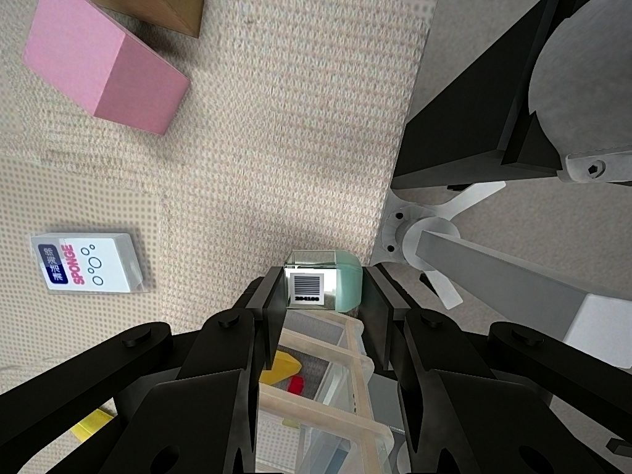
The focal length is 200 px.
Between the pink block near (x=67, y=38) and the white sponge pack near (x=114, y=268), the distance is 0.224 m.
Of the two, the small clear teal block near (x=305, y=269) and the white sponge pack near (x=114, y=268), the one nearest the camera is the small clear teal block.
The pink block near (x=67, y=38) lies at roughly 0.153 m from the camera.
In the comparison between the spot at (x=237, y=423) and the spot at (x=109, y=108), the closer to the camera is the spot at (x=237, y=423).
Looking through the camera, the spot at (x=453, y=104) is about 0.313 m away.
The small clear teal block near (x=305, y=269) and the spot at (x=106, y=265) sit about 0.307 m from each other.
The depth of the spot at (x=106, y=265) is 0.248 m.
